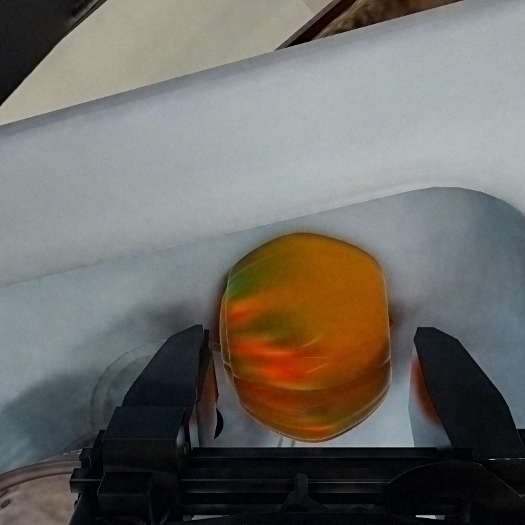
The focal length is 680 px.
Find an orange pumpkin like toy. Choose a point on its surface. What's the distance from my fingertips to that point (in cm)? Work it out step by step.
Where the fingertips would meet: at (313, 363), depth ≈ 18.2 cm
Orange pumpkin like toy: at (311, 366), depth ≈ 17.0 cm
Ahead = object depth - fingertip depth = 17.0 - 18.2 = -1.2 cm
Right of the fingertips ≈ -0.1 cm
Down from the fingertips ≈ -0.1 cm
Straight-line distance = sqrt(ahead^2 + right^2 + down^2) = sqrt((-1.2)^2 + (-0.1)^2 + (-0.1)^2) = 1.2 cm
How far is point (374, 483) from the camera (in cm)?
13.8
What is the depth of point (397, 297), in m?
0.195
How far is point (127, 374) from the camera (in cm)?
21.0
